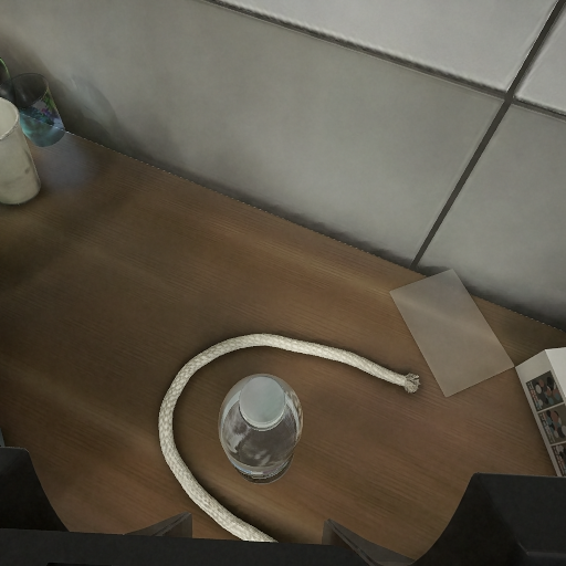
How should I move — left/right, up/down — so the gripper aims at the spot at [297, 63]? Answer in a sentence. Slide 2.0 cm to the right and 18.4 cm up.
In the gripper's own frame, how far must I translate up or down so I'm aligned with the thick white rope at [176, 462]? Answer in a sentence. In the gripper's frame, the vertical correction needed to align with the thick white rope at [176, 462] is 17.3 cm down.
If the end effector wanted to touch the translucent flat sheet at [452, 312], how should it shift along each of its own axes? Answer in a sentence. In the end effector's own frame, reaching the translucent flat sheet at [452, 312] takes a move of 20.7 cm to the right, 8.1 cm down and 35.6 cm forward.
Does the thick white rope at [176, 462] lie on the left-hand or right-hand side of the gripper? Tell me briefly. Left.
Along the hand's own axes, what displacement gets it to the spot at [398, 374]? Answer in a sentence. The fingertips will meet the spot at [398, 374] after a gripper-frame move of 13.0 cm to the right, 12.3 cm down and 28.7 cm forward.
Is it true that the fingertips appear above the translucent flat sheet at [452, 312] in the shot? No.
